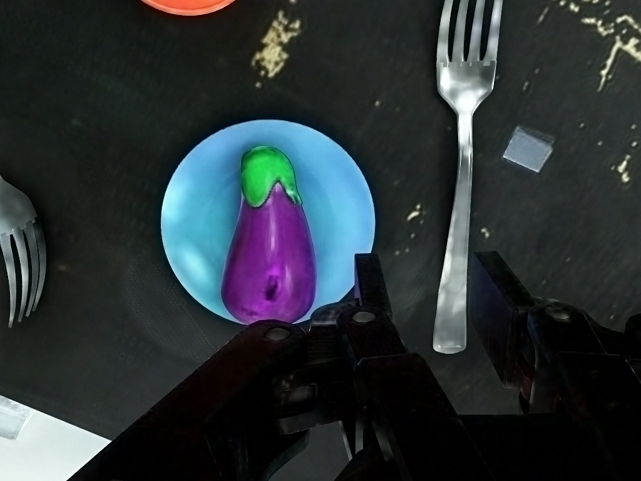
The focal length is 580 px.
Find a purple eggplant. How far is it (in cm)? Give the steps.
Location: (262, 252)
Edges: (234, 231), (312, 244)
Apparent size = √((312 - 234)² + (244 - 231)²) = 79 px
Real size ≈ 3.4 cm
Distance from the camera = focal length × real size / apparent size = 580 × 3.4 / 79 = 25.0 cm
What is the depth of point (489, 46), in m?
0.243
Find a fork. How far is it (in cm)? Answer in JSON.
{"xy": [472, 81], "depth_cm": 25.1}
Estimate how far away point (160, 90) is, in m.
0.253
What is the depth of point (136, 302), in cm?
28.9
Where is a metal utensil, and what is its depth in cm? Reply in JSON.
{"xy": [12, 214], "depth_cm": 25.5}
